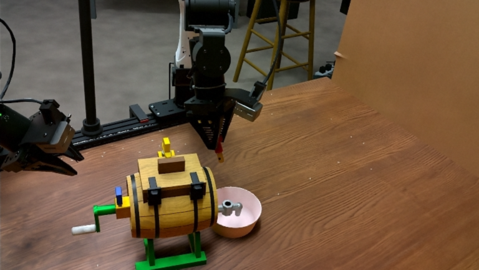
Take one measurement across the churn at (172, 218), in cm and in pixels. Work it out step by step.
Physical span ≈ 15.5 cm
Edges: (129, 219), (217, 217)
Span in pixels = √((217 − 129)² + (219 − 217)²) = 88 px
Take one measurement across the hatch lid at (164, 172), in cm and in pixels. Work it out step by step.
Physical span ≈ 10.7 cm
Edges: (140, 176), (201, 168)
Span in pixels = √((201 − 140)² + (176 − 168)²) = 62 px
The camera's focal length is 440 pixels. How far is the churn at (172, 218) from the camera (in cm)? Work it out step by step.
Distance from the camera = focal length × physical span ÷ span in pixels = 440 × 15.5 ÷ 88 = 77.5 cm
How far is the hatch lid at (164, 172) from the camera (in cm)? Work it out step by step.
Distance from the camera = focal length × physical span ÷ span in pixels = 440 × 10.7 ÷ 62 = 75.9 cm
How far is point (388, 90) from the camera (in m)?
1.329
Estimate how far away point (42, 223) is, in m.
0.889
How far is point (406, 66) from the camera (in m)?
1.253
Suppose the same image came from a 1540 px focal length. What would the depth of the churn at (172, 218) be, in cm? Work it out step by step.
Distance from the camera = focal length × physical span ÷ span in pixels = 1540 × 15.5 ÷ 88 = 271.2 cm
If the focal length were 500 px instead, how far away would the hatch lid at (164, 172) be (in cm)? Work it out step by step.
Distance from the camera = focal length × physical span ÷ span in pixels = 500 × 10.7 ÷ 62 = 86.3 cm
